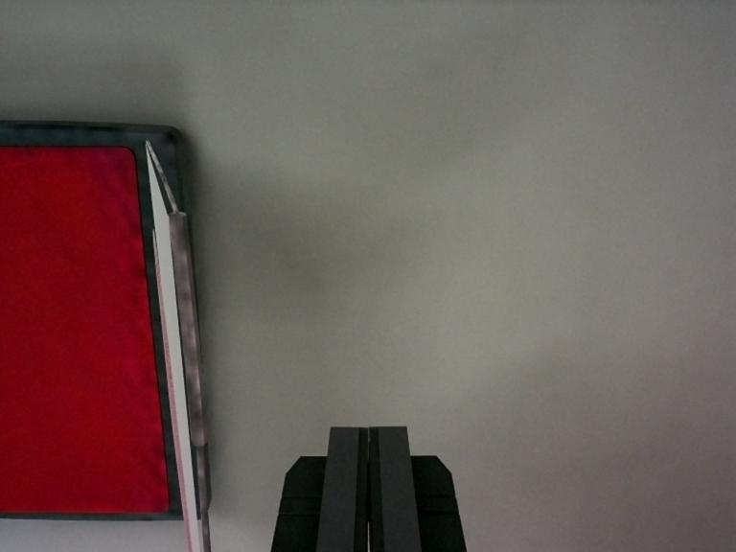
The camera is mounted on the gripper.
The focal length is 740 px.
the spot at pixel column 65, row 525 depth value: 24 centimeters.
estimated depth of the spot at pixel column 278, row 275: 21 centimeters.
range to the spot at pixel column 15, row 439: 22 centimeters.
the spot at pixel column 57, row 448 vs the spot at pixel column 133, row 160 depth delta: 3 centimeters.
